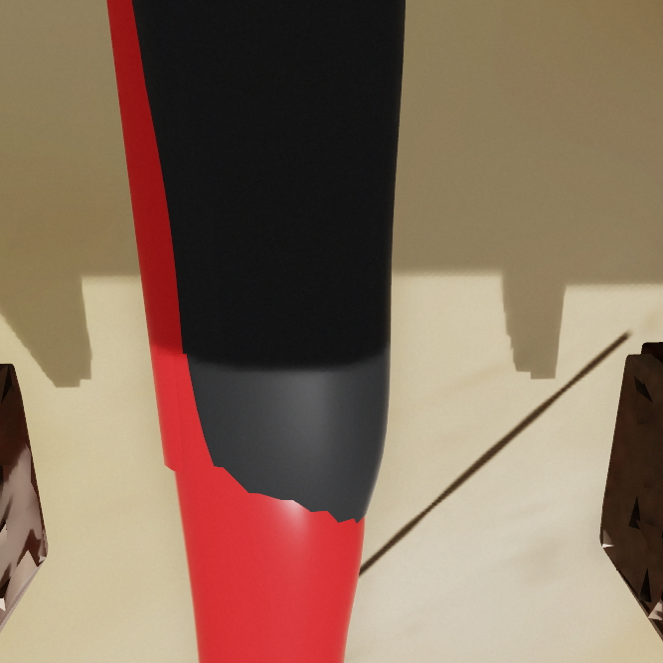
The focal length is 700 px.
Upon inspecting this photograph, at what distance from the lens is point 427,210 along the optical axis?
95mm

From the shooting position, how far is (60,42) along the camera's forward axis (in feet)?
0.291

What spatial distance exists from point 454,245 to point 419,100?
0.062 ft

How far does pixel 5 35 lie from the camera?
0.088 metres

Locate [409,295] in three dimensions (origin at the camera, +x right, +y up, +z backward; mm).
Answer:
(11, 5, -98)

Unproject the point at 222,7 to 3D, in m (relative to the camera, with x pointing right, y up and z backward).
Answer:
(-0.010, 0.030, -0.069)

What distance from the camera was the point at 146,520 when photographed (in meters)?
0.108

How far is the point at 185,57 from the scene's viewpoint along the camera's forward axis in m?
0.071

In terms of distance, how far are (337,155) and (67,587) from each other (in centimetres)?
8.3

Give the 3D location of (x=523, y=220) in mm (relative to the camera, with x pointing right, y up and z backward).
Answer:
(26, 15, -96)

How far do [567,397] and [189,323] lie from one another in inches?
2.24

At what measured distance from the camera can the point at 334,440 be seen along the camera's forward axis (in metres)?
0.083

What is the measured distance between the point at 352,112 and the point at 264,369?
29 millimetres

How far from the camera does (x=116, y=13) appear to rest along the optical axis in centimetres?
7.4

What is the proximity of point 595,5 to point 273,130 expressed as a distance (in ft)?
0.150

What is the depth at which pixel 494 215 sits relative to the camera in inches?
3.76

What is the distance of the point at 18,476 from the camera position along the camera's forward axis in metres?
0.068

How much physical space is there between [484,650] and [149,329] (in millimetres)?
80
